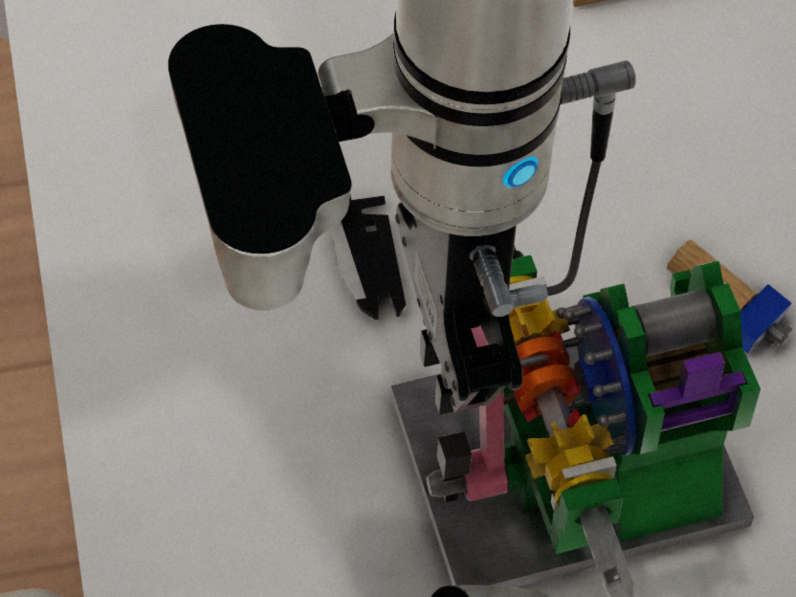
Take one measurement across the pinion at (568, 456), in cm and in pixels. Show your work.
True size ≈ 3.7 cm
Edge pixels: (533, 475), (610, 435)
Size in the image = √((610 - 533)² + (475 - 435)²) = 87 px
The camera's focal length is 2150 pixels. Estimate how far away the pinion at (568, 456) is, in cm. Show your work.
Depth = focal length · true size / size in the image = 2150 · 3.7 / 87 = 91.4 cm
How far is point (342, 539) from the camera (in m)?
0.996
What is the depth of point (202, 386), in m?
1.042
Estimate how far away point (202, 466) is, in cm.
101.8
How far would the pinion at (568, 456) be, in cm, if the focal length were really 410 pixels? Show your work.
Depth = focal length · true size / size in the image = 410 · 3.7 / 87 = 17.4 cm
